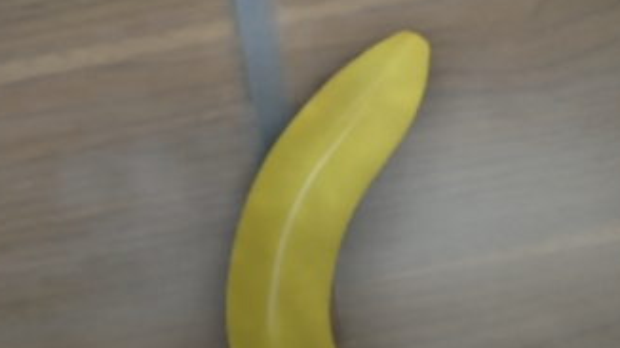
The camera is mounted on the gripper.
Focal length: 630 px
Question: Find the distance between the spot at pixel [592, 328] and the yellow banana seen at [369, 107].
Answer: Roughly 0.120 meters.

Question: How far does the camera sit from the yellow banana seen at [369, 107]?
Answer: Roughly 0.222 meters.

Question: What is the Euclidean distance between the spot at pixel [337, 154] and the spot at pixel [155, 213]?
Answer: Roughly 0.082 meters.

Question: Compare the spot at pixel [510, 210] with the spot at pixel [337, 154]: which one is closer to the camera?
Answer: The spot at pixel [337, 154].

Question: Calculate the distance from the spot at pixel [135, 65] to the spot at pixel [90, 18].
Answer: Roughly 0.029 meters.

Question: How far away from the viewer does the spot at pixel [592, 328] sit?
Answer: Roughly 0.254 meters.

